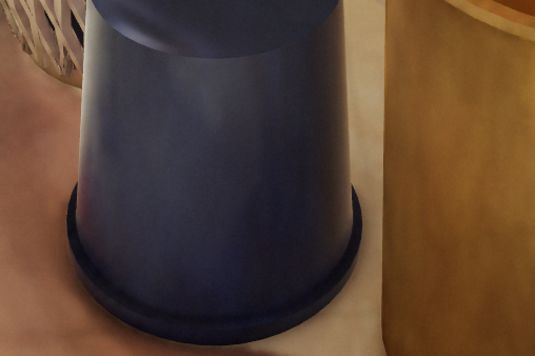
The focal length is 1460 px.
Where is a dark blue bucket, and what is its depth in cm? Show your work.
Position in the image: (199, 18)
Endpoints: (80, 125), (348, 125)
Size in the image = 348 − 80 = 268 px
Actual size ≈ 22.8 cm
Depth = focal length × actual size ÷ size in the image = 1460 × 22.8 ÷ 268 = 124.2 cm
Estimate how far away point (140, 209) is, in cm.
123.2
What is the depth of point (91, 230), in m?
1.311
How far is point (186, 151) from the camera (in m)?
1.174
